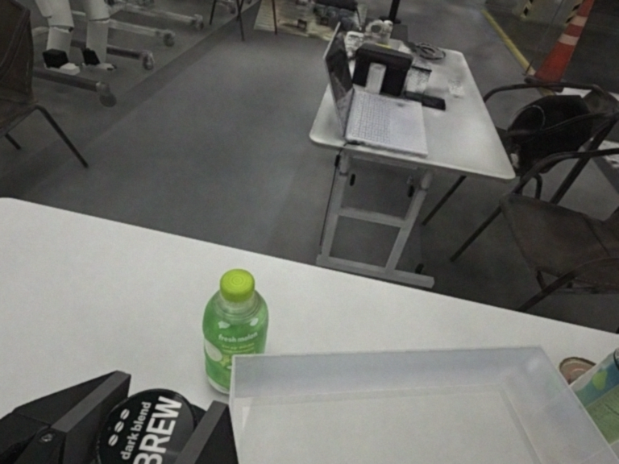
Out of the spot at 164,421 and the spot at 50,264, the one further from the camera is the spot at 50,264.
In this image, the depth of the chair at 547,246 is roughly 1.283 meters.
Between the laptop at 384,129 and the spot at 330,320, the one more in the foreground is the spot at 330,320.
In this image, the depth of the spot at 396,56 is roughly 1.315 meters.
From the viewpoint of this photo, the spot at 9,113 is 1.472 meters away.
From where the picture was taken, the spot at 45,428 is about 0.126 meters away.
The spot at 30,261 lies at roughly 0.505 meters from the camera.
